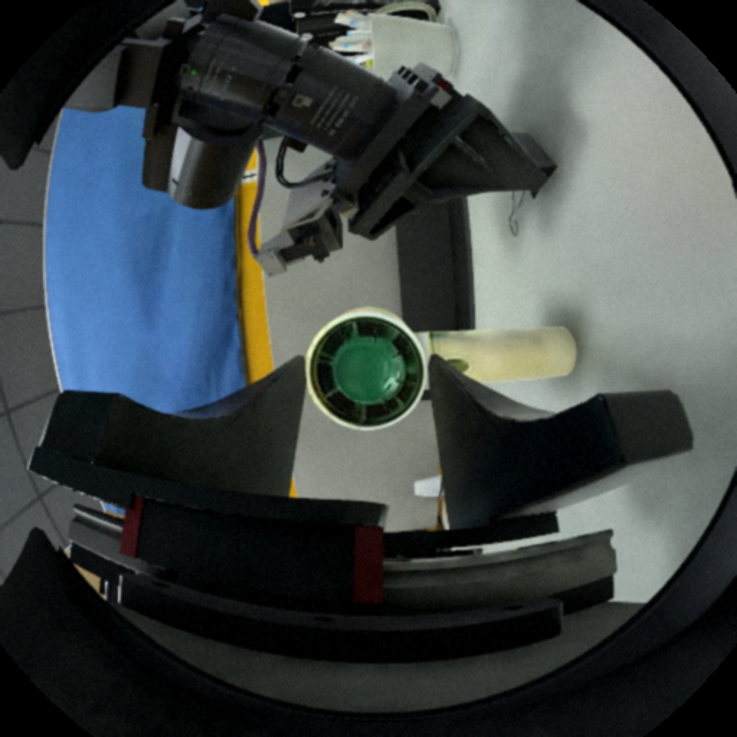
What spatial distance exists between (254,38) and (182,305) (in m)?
0.711

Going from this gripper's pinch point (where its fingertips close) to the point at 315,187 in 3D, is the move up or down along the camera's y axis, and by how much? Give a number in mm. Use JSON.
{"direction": "up", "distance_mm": 112}

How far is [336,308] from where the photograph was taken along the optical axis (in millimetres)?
503

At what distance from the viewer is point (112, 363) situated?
0.697m

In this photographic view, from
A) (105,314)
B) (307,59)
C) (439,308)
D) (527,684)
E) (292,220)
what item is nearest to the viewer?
(527,684)

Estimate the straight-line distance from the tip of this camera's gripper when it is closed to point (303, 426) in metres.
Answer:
0.439

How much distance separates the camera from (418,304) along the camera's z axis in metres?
0.464

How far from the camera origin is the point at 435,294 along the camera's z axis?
455 mm

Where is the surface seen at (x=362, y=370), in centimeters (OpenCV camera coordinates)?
(-0.3, 0.1, 15.0)

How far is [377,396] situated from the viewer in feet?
0.505

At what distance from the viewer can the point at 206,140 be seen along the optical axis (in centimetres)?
12.8

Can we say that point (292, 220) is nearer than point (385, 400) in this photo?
No

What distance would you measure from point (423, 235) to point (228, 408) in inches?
16.84

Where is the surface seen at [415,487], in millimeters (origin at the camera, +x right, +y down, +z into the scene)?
(89, 227, 572)

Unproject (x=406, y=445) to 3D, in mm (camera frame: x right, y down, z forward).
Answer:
(69, 140, 561)

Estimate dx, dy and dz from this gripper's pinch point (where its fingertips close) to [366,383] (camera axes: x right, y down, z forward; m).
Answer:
(0.000, 0.015, 0.008)

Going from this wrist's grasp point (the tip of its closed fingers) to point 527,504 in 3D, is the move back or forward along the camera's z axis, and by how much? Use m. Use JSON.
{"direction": "back", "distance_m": 0.091}

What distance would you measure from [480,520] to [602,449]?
0.185ft

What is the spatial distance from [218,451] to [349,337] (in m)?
0.096

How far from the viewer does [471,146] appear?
13.4 cm

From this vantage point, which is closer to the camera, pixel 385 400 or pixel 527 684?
pixel 527 684

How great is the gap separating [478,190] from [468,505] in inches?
6.45

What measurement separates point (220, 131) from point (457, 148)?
0.434 ft

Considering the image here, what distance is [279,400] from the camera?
11.3 cm

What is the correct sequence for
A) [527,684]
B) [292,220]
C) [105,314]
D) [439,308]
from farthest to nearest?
1. [105,314]
2. [439,308]
3. [292,220]
4. [527,684]

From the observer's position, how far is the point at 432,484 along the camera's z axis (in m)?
0.570

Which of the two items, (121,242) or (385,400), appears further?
(121,242)
